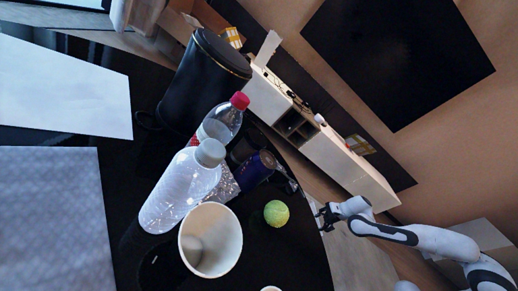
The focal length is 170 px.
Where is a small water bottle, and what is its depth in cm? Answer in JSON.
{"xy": [190, 188], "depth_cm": 17.7}
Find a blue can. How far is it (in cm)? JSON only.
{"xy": [260, 168], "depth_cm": 36.2}
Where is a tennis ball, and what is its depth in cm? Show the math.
Location: (278, 209)
Edges: (264, 207), (287, 219)
Size in the image = √((287 - 264)² + (219 - 207)²) = 26 px
True size ≈ 6.1 cm
Depth = focal length · true size / size in the image = 170 · 6.1 / 26 = 39.9 cm
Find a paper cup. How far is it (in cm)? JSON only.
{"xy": [214, 251], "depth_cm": 26.2}
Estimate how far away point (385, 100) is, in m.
1.644
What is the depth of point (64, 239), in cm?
19.7
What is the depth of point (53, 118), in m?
0.264
